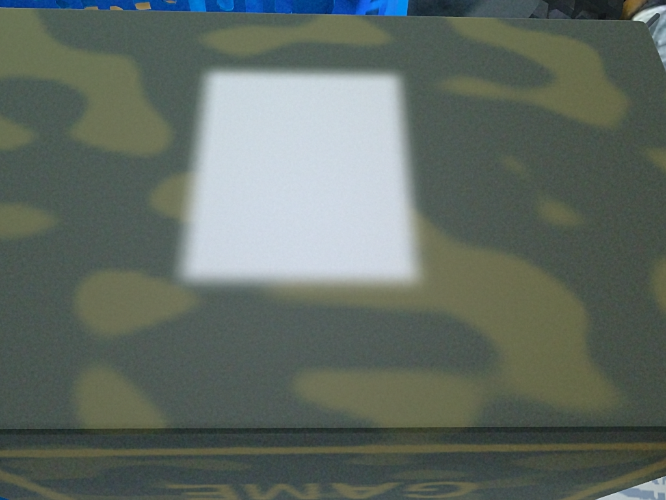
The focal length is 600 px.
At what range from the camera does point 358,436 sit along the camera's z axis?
0.124ft

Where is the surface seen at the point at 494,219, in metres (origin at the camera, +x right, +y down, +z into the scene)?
(0.012, -0.002, 0.044)

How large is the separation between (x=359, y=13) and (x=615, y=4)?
0.177m

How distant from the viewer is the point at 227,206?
44 millimetres

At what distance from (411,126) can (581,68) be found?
17 millimetres

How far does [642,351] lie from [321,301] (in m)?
0.021

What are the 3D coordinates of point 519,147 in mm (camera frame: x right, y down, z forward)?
(15, -8, 48)

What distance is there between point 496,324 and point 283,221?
0.016m

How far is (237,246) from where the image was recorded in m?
0.042

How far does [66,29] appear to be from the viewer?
0.053 metres

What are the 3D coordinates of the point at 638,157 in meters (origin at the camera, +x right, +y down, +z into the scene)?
(0.024, -0.007, 0.048)

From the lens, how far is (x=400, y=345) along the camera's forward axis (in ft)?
0.128

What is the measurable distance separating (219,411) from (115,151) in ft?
0.073

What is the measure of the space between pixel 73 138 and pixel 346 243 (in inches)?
0.90

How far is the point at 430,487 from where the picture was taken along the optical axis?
56 mm

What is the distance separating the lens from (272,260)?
4.2 centimetres

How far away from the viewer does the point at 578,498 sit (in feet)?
0.206

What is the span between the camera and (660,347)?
0.040 metres
